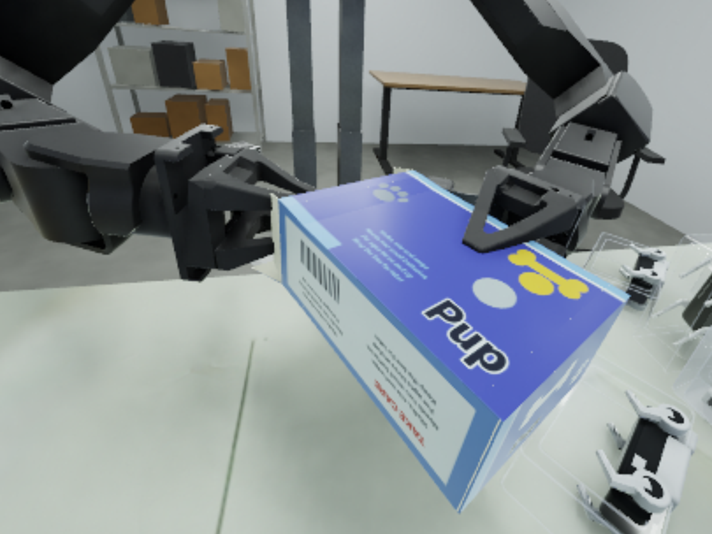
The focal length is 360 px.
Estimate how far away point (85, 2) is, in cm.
41.7
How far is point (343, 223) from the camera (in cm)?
21.6
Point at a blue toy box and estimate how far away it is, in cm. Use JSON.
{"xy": [356, 276], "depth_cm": 17.6}
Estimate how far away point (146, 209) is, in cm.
24.1
